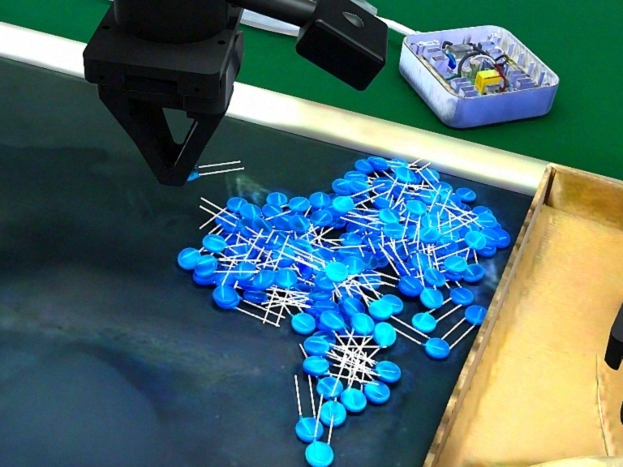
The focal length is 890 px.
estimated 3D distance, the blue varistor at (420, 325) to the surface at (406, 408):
0.06 m
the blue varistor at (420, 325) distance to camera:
0.49 m
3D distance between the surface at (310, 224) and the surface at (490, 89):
0.23 m
